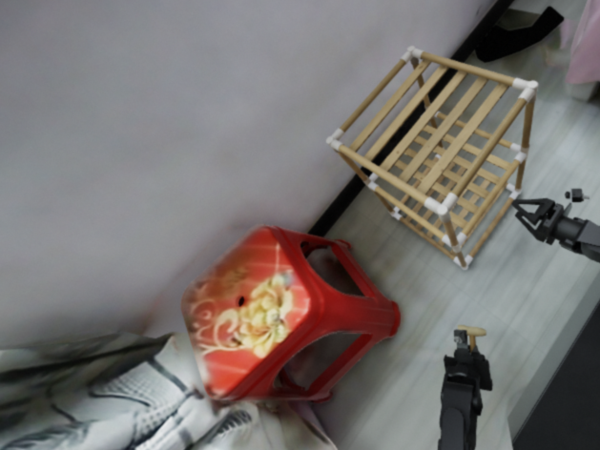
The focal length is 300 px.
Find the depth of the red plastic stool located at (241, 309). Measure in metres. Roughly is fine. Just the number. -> 0.80
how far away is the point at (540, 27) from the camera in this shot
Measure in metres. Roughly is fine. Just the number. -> 0.96
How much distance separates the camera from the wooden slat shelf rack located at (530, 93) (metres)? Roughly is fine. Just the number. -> 0.45
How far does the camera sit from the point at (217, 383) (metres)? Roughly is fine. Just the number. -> 0.77
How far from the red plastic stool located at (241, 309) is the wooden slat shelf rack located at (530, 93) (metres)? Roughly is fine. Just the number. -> 0.79
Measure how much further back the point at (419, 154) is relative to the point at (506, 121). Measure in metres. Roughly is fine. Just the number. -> 0.11
